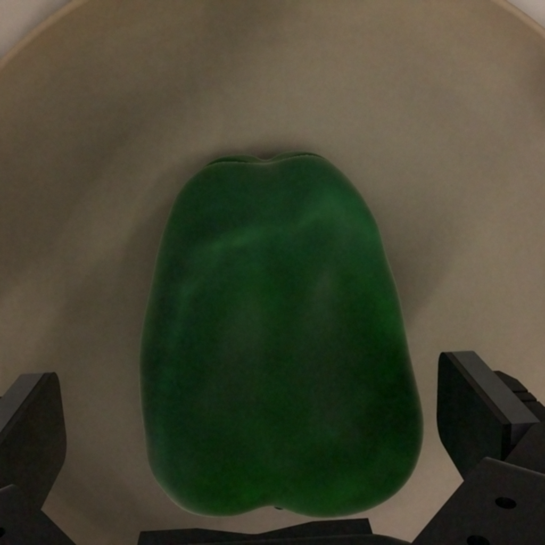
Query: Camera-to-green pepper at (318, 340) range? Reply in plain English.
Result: Relative to the camera, the green pepper at (318, 340) sits at a depth of 14.7cm.
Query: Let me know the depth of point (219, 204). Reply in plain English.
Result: The depth of point (219, 204) is 15.0cm.
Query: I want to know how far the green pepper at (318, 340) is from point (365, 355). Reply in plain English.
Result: The distance from the green pepper at (318, 340) to point (365, 355) is 1.2cm.
